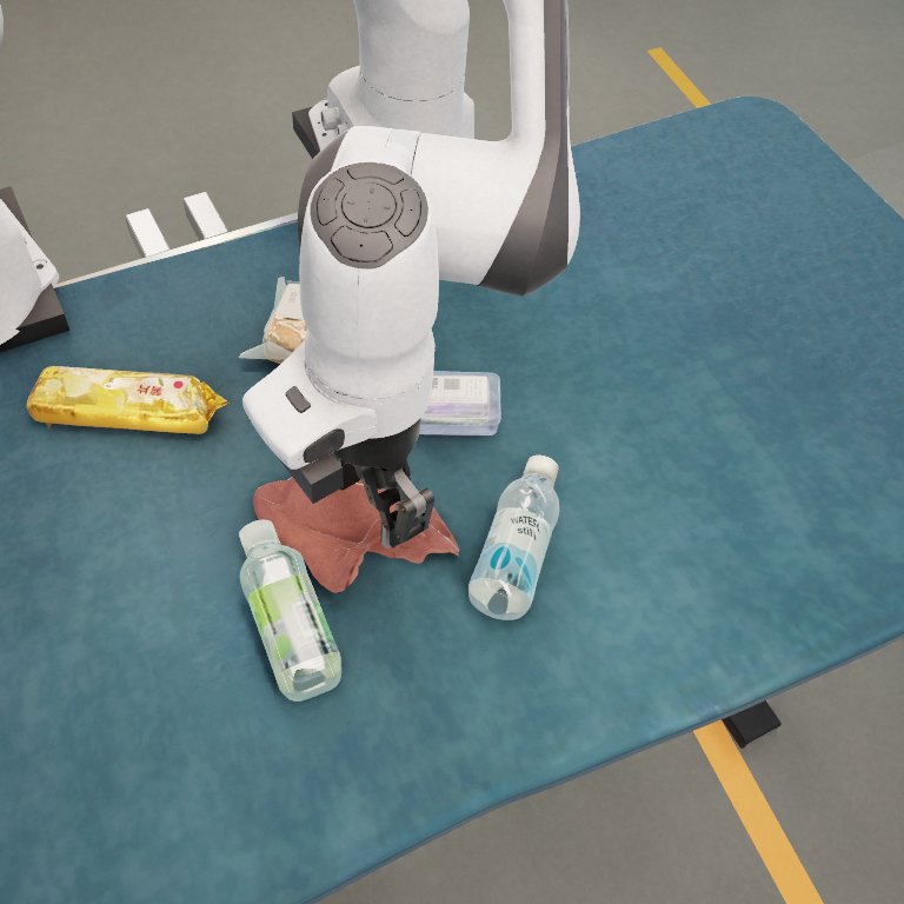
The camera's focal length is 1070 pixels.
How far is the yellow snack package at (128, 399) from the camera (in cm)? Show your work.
Real size: about 18.4 cm
Endpoints: (29, 395), (226, 404)
Size in the image = sqrt((226 - 29)^2 + (404 - 395)^2) = 197 px
Depth = focal length * real size / size in the image = 1070 * 18.4 / 197 = 99.9 cm
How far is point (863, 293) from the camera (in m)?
1.20
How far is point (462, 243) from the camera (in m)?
0.70
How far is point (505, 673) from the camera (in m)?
0.92
